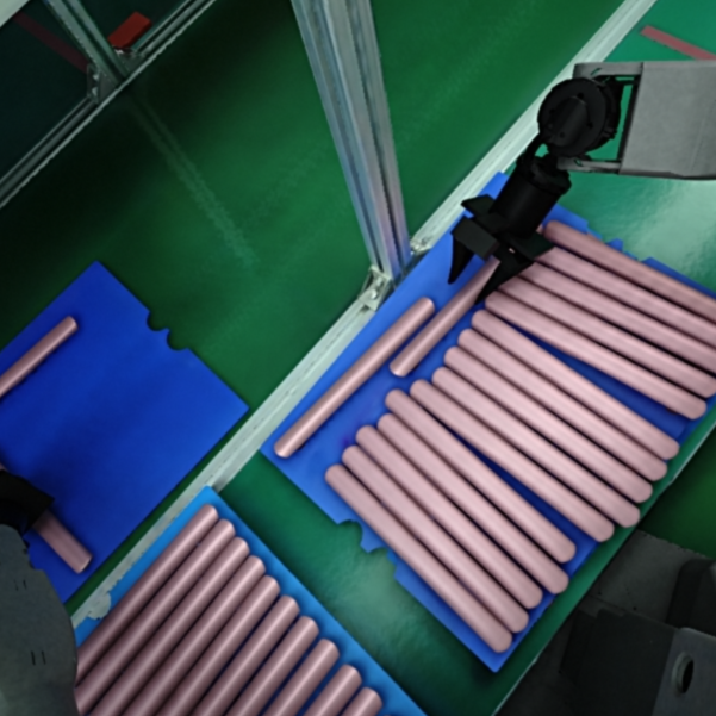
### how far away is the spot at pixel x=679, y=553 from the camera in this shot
Approximately 98.3 cm.

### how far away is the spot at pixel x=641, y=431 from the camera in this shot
Approximately 55.7 cm.

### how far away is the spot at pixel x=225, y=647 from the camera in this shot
Approximately 53.7 cm.

